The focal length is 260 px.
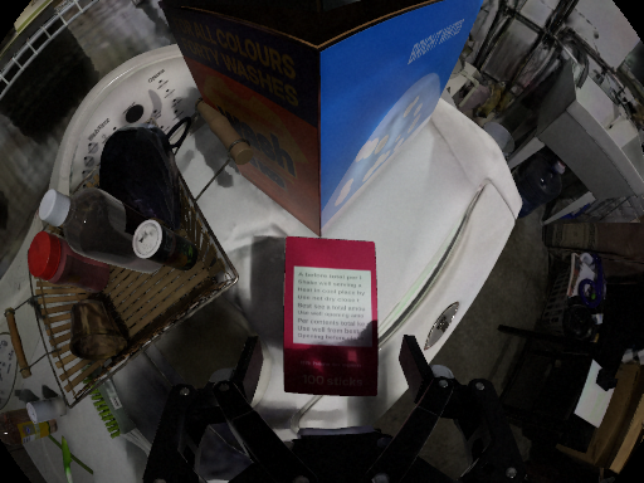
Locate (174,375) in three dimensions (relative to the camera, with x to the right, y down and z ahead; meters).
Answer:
(-0.206, 0.187, 0.289)

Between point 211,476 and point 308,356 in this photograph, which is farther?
point 211,476

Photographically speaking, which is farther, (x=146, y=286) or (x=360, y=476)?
(x=146, y=286)

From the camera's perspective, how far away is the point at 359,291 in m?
0.181

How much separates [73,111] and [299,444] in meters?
0.799

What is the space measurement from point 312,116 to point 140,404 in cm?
44.8

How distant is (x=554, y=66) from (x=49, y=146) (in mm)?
2132

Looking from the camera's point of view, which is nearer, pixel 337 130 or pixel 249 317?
pixel 337 130

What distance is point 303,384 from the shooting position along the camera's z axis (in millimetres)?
162

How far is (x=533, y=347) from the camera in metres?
1.117

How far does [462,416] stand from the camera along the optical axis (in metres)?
0.094

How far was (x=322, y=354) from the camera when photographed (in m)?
0.169

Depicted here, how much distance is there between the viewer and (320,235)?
33.4cm

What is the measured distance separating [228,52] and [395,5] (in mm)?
282

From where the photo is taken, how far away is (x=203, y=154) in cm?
37.9

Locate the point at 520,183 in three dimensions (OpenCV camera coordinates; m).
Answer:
(1.114, -0.329, 1.142)

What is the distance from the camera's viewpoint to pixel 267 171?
268mm

